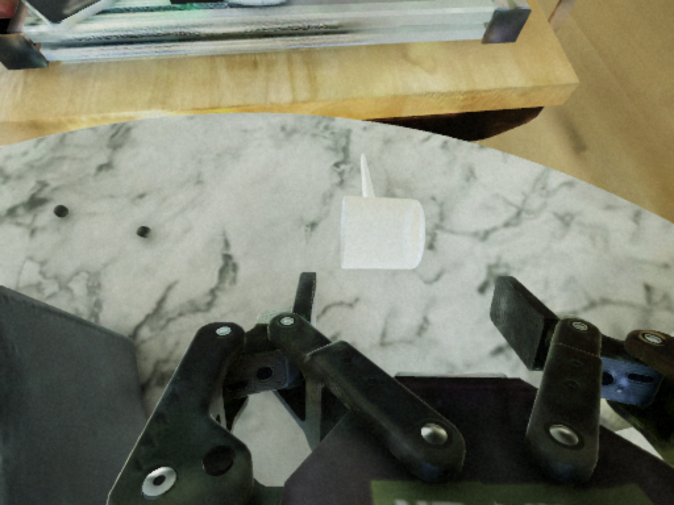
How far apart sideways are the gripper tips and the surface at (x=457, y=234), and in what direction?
right by 58 millimeters
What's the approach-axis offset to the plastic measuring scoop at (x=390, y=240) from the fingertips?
~49 millimeters
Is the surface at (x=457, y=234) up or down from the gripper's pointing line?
down
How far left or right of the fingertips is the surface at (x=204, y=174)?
left by 128 millimeters
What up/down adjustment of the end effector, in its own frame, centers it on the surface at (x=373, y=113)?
up by 68 millimeters
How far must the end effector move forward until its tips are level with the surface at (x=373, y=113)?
~250 millimeters
